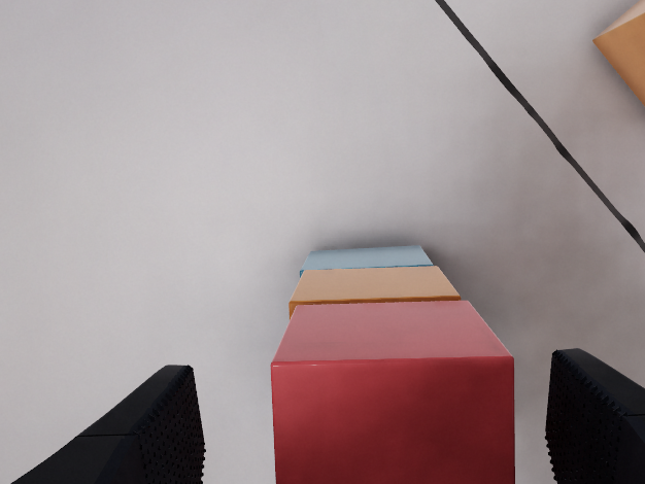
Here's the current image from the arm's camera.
Which one is more distant from the lens: pixel x=287, y=60 or the orange block at x=412, y=285? pixel x=287, y=60
What depth would a depth sensor at the camera report for pixel x=105, y=203, in cm? 22
How far away from the viewer does pixel x=139, y=2 sit, in cm? 21
What's the distance from my viewpoint to pixel x=384, y=158, in cm? 21
Less than 8.5 centimetres between the lens and pixel x=598, y=8? No.
Which is farther out, pixel x=345, y=294 or pixel x=642, y=265? pixel x=642, y=265
